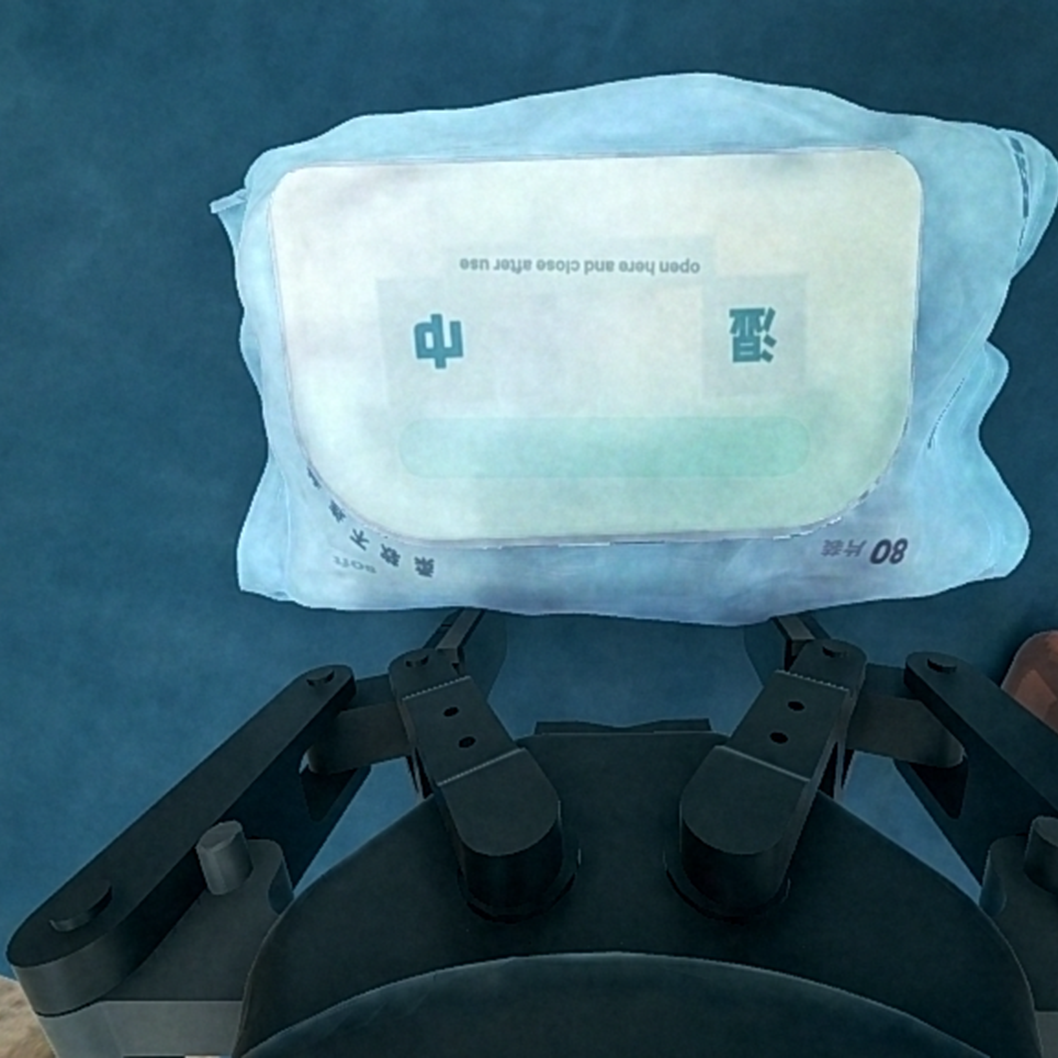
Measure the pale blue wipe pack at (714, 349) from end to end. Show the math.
Physical size ≈ 16.6 cm
Endpoints: (240, 329), (1008, 362)
Size in the image = √((1008 - 240)² + (362 - 329)²) = 769 px
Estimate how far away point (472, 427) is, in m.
0.09
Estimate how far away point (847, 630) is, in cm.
16.9
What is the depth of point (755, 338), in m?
0.09
